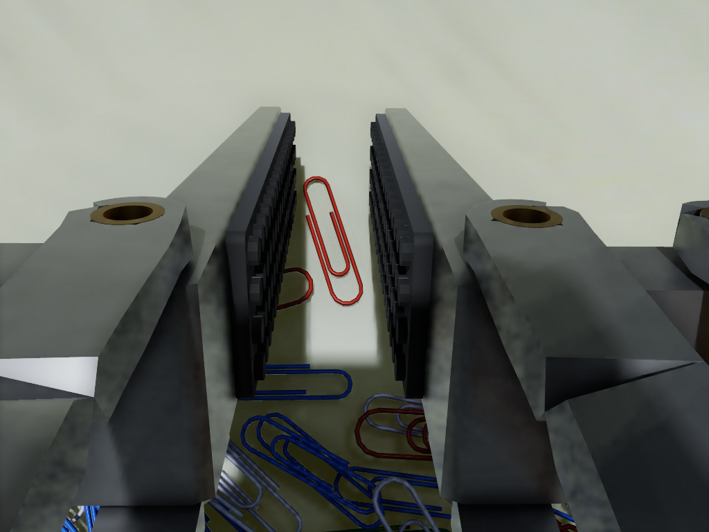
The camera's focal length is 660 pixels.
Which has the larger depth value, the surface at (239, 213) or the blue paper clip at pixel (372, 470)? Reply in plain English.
The blue paper clip at pixel (372, 470).
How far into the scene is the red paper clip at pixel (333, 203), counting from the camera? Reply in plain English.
About 15.2 cm.
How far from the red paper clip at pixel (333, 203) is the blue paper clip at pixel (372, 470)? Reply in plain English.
I'd say 5.9 cm.
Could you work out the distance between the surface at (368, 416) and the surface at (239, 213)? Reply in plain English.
Best guess: 7.5 cm.
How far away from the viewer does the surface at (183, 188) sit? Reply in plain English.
Roughly 7.9 cm.
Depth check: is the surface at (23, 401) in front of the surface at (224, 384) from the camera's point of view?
yes
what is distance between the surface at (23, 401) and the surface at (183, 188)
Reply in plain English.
Just about 5.1 cm.
